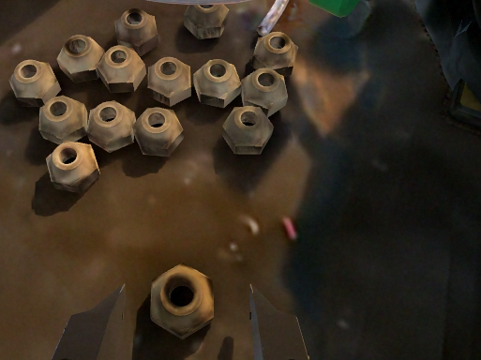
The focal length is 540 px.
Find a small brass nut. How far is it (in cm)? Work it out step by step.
Location: (234, 130)
Opposite edges: (222, 129), (272, 129)
Apparent size = 272 − 222 = 50 px
Real size ≈ 2.3 cm
Distance = focal length × real size / apparent size = 540 × 2.3 / 50 = 24.8 cm
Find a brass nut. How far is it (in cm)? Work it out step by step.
Location: (164, 315)
Opposite edges: (181, 262), (181, 339)
Apparent size = 339 − 262 = 77 px
Real size ≈ 2.8 cm
Distance = focal length × real size / apparent size = 540 × 2.8 / 77 = 19.6 cm
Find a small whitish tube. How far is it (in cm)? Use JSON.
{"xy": [265, 29], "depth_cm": 27.3}
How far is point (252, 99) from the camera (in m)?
0.248
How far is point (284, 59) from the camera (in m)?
0.256
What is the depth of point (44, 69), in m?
0.250
